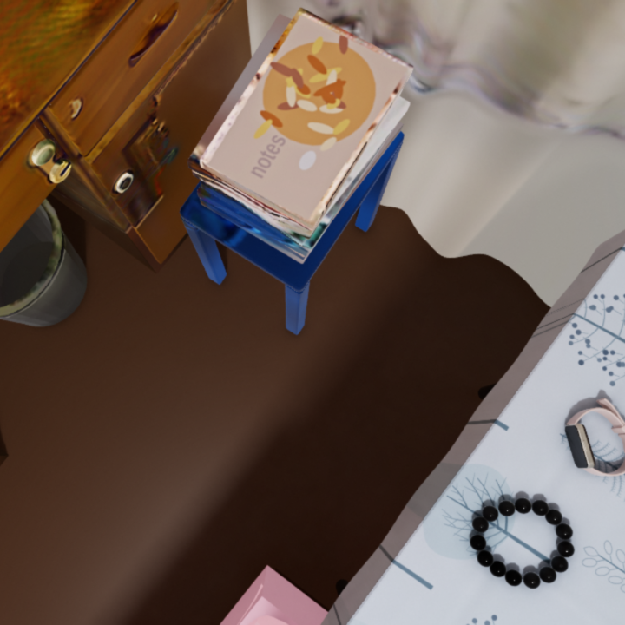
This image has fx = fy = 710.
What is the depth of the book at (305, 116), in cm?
93.3
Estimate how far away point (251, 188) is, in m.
0.89
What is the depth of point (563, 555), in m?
0.67
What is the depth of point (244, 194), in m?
0.92
